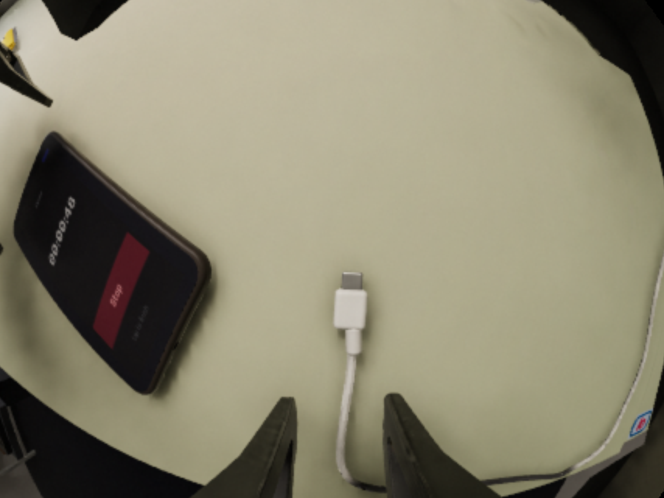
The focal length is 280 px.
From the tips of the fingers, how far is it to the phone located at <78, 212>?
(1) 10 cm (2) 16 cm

(2) 16 cm

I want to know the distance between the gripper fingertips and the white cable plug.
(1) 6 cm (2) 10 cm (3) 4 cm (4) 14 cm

(3) 4 cm

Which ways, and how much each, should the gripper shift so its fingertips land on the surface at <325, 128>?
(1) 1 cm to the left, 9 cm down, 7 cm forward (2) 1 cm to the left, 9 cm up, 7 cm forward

(2) 1 cm to the left, 9 cm up, 7 cm forward

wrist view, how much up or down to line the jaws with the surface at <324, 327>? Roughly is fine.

1 cm up.

